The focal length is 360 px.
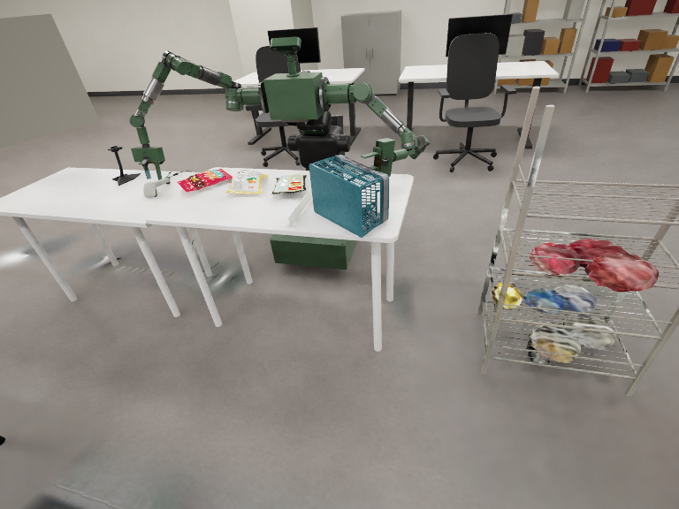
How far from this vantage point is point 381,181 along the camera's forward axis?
1.34 metres

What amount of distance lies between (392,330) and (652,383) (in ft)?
3.91

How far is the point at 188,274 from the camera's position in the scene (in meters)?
2.55

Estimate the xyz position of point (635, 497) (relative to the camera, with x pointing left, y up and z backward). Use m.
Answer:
(-1.052, -0.867, -1.289)

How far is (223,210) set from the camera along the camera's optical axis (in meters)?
1.64

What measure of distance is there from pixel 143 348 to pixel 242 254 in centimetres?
76.2

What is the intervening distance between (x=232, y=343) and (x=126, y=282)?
1079mm

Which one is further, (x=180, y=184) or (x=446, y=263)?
(x=446, y=263)

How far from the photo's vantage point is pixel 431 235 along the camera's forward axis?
2.71m

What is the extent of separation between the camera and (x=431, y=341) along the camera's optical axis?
75.44 inches

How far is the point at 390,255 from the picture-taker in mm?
1978

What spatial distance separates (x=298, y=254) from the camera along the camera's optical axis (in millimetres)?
2377

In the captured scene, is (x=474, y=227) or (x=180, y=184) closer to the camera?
(x=180, y=184)

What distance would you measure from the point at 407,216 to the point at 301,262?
104.5cm

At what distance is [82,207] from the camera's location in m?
1.86

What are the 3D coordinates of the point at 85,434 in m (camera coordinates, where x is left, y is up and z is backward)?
(1.152, -0.815, -1.641)
